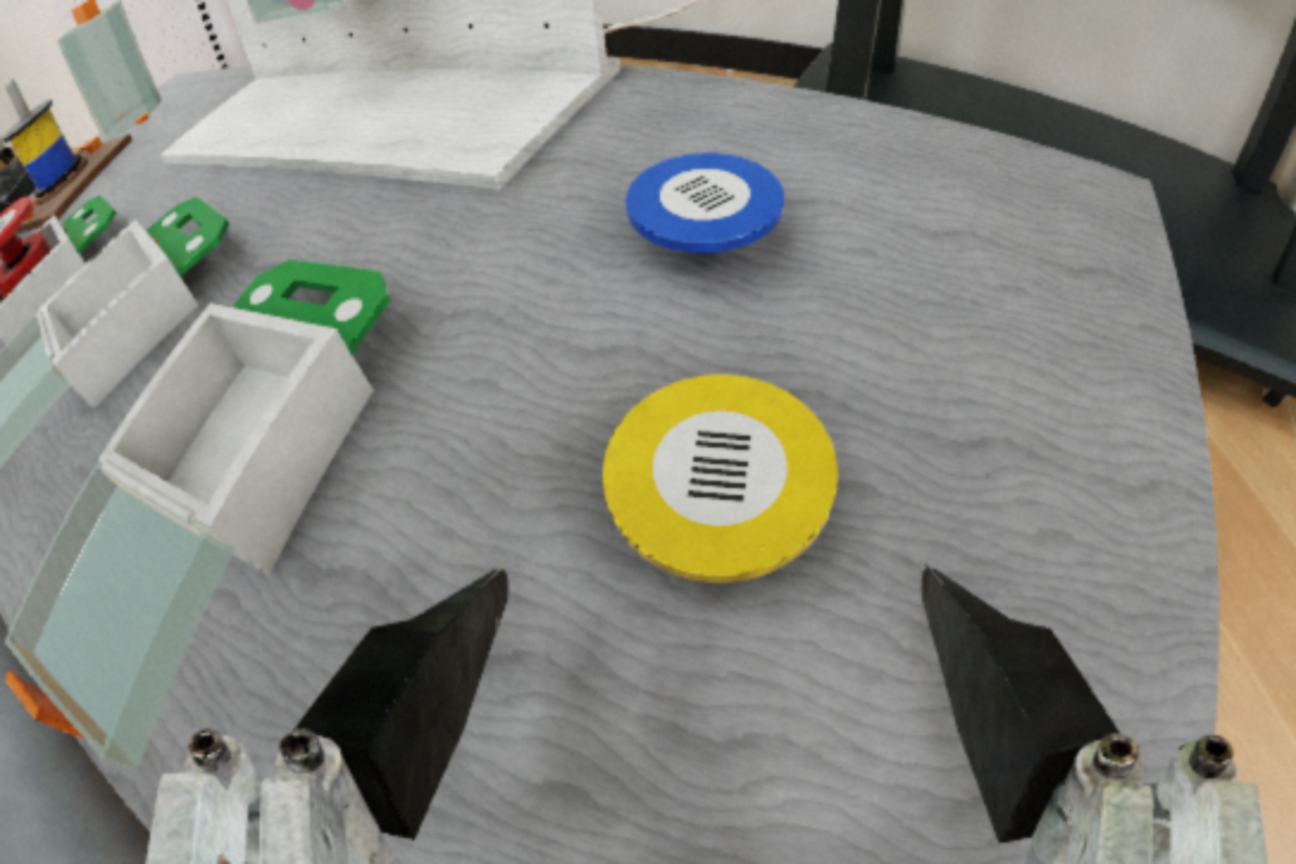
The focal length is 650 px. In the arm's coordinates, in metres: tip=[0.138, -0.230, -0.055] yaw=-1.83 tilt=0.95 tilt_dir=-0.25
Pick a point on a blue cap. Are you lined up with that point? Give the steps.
Blue cap: at (744, 198)
Spot straight below the gripper: (717, 622)
Gap right in the image ≈ 0.009 m
Gap up in the image ≈ 0.149 m
Image right, in the arm's axes = (cos(yaw), sin(yaw)) = (cos(-1.83), sin(-1.83)) = (-0.256, -0.967)
Image up, in the arm's axes = (-sin(yaw), cos(yaw)) = (0.967, -0.256)
Move = gap right * image right + gap up * image up = 0.009 * (-0.256, -0.967) + 0.149 * (0.967, -0.256) = (0.142, -0.047) m
Goal = tip + move = (0.138, -0.230) + (0.142, -0.047) = (0.280, -0.277) m
Distance to move = sqrt(0.142^2 + (-0.047)^2) = 0.150 m
Lined up (within 0.02 m)? 0.150 >= 0.02, so no
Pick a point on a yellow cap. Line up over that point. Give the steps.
Yellow cap: at (706, 453)
Spot straight below the gripper: (717, 622)
Gap right in the image ≈ -0.003 m
Gap up in the image ≈ 0.038 m
Image right, in the arm's axes = (cos(yaw), sin(yaw)) = (cos(-1.83), sin(-1.83)) = (-0.256, -0.967)
Image up, in the arm's axes = (-sin(yaw), cos(yaw)) = (0.967, -0.256)
Move = gap right * image right + gap up * image up = -0.003 * (-0.256, -0.967) + 0.038 * (0.967, -0.256) = (0.038, -0.007) m
Goal = tip + move = (0.138, -0.230) + (0.038, -0.007) = (0.176, -0.237) m
Distance to move = sqrt(0.038^2 + (-0.007)^2) = 0.039 m
Lined up already (within 0.02 m)? 0.039 >= 0.02, so no
